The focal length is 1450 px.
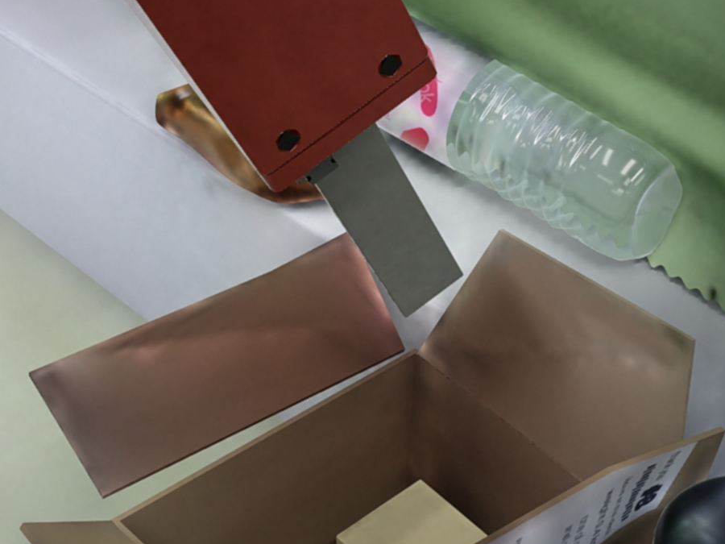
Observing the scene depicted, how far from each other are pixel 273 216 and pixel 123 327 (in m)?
0.182

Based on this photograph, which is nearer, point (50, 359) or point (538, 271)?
point (538, 271)

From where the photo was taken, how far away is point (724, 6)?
533 mm

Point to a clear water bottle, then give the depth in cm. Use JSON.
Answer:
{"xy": [545, 172], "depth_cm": 62.2}

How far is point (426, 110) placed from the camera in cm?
66.0

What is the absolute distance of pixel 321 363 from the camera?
23.68 inches

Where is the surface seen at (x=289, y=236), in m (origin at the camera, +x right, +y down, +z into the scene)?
(-0.034, -0.017, 0.680)

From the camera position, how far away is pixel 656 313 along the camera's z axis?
2.017ft

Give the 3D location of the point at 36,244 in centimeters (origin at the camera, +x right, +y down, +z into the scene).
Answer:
(-19.8, -1.7, 88.5)

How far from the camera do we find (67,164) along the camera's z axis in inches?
32.08

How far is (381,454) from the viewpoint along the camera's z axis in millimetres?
644

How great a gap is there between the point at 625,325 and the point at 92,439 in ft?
0.683

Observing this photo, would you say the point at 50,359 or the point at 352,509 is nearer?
the point at 352,509

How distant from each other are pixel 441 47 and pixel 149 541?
26.1 cm

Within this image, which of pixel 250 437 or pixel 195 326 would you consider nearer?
pixel 195 326

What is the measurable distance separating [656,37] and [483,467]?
0.192m

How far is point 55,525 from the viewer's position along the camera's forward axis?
496 mm

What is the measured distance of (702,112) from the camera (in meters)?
0.580
